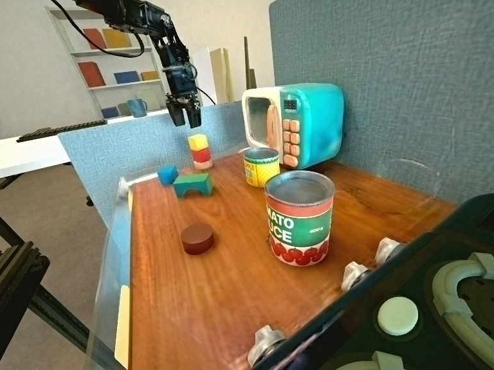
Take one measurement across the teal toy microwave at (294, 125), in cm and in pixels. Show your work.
Actual span ≈ 15.0 cm
Endpoints: (290, 84), (300, 169)
Span in the image = sqrt((300 - 290)^2 + (169 - 84)^2) = 86 px
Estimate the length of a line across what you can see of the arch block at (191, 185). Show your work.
Actual span ≈ 6.7 cm
Endpoints: (173, 187), (212, 183)
Span in the image = sqrt((212 - 173)^2 + (187 - 183)^2) = 39 px
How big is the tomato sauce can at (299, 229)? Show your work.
Actual span ≈ 10.4 cm
Endpoints: (299, 170), (299, 266)
Span in the image = 266 - 170 = 96 px
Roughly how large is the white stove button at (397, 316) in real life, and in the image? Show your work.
Actual span ≈ 2.3 cm
Endpoints: (397, 296), (397, 335)
Span in the image = 335 - 296 = 39 px
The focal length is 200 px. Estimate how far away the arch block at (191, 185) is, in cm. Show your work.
Distance from the camera = focal length * actual span / span in the image = 200 * 6.7 / 39 = 34.4 cm
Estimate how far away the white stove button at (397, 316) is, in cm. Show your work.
Distance from the camera = focal length * actual span / span in the image = 200 * 2.3 / 39 = 11.8 cm
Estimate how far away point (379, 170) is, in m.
0.343
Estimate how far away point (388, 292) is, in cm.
13.5
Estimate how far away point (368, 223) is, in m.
0.248
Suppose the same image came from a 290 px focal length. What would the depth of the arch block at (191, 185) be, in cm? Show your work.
Distance from the camera = focal length * actual span / span in the image = 290 * 6.7 / 39 = 49.8 cm
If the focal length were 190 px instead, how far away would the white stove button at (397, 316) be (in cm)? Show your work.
Distance from the camera = focal length * actual span / span in the image = 190 * 2.3 / 39 = 11.2 cm
